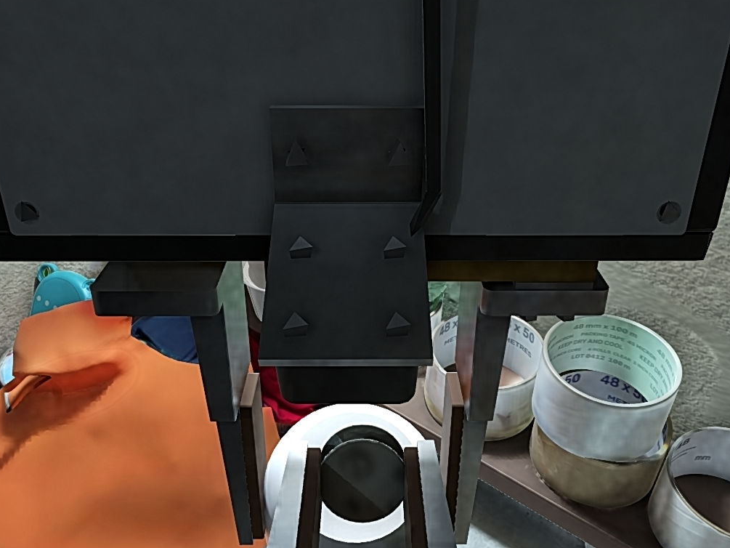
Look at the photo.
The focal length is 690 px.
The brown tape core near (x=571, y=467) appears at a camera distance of 42.6 cm.
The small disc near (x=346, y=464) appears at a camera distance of 15.2 cm.
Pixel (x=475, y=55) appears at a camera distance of 11.8 cm.
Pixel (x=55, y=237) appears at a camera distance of 13.3 cm.
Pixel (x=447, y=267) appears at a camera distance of 14.2 cm.
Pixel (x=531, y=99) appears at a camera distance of 12.2 cm.
